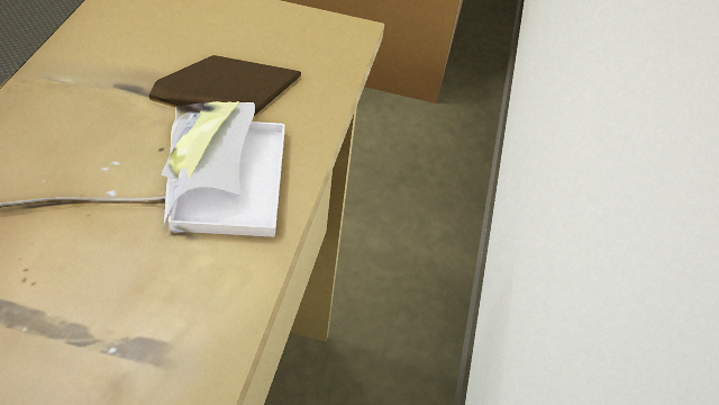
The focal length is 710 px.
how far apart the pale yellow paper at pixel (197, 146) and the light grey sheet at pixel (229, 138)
0.042 metres

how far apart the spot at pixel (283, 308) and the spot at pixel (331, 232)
0.288 metres

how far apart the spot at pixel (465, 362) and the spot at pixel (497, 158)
0.622 metres

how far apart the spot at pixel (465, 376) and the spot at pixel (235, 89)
0.817 metres

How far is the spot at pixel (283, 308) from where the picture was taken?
1.006 metres

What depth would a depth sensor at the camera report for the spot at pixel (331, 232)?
1.271 metres

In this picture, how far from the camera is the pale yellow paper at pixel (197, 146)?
0.733 metres

